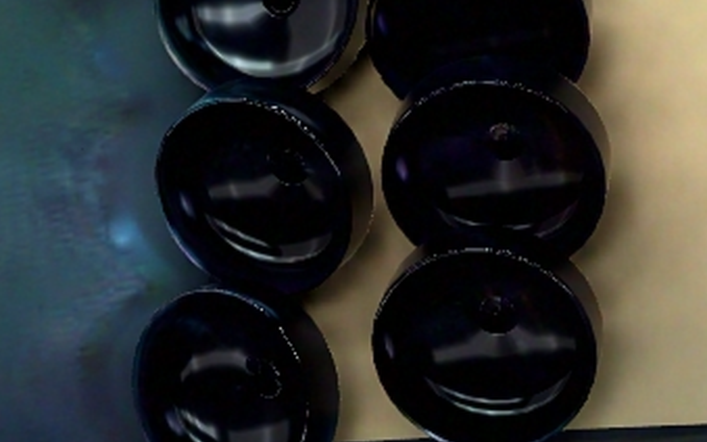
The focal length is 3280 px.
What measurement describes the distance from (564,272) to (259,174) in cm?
13.2

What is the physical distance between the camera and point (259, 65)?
116.4 centimetres

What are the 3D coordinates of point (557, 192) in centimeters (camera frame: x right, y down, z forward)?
(7.0, -1.0, 111.6)

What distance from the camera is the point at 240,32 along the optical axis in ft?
3.831

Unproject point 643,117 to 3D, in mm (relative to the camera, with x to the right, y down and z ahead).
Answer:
(98, -35, 1112)

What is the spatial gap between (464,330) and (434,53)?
3.81 inches

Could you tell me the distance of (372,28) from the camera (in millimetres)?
1104

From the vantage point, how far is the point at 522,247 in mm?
1076

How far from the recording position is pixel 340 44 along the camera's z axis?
3.702 feet

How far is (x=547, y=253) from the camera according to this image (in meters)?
1.080

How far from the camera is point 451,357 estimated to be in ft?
3.671

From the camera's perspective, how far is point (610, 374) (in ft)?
3.630

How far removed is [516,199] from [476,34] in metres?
0.059

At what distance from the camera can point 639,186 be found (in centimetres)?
111.0

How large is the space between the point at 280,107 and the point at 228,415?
12.2 centimetres

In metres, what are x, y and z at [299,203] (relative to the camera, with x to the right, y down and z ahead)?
(-0.019, -0.006, 1.152)
